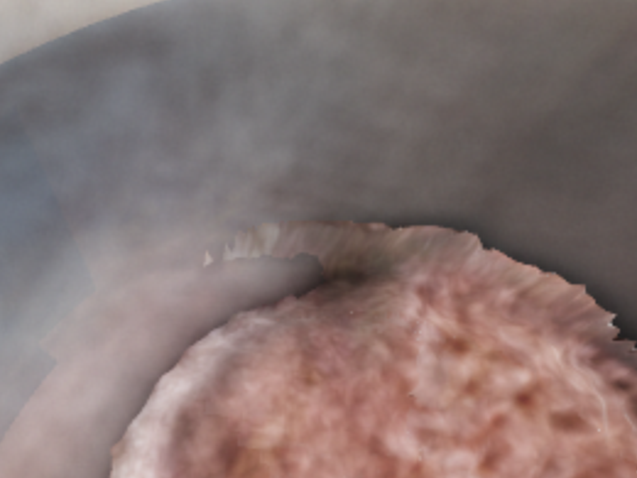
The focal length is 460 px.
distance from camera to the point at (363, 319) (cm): 15.2
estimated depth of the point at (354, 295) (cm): 16.4
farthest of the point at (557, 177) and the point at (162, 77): point at (557, 177)
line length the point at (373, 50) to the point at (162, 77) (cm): 4.3
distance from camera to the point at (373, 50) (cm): 9.3
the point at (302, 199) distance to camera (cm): 14.0
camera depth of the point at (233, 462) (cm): 11.7
